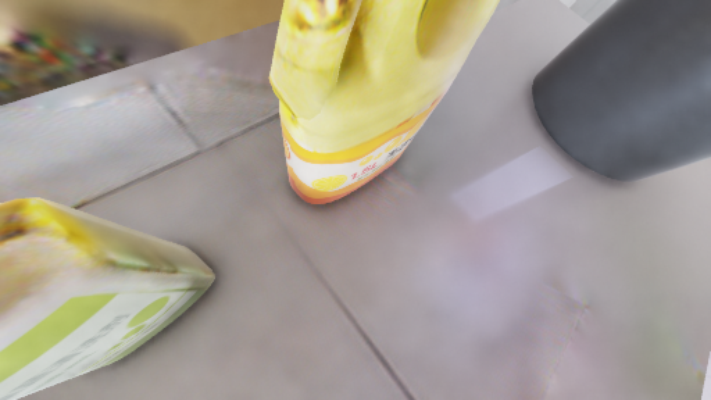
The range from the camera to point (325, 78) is 98 mm.
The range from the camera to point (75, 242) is 85 mm.
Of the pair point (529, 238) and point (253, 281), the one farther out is point (529, 238).
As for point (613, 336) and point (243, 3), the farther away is point (613, 336).
